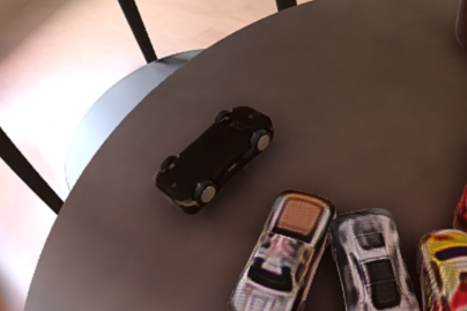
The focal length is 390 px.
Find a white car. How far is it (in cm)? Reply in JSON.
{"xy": [385, 296], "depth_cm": 14.3}
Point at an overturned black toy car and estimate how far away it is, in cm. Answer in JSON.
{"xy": [192, 167], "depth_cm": 19.0}
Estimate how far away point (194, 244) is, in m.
0.188
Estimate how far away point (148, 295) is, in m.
0.176
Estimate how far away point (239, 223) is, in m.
0.191
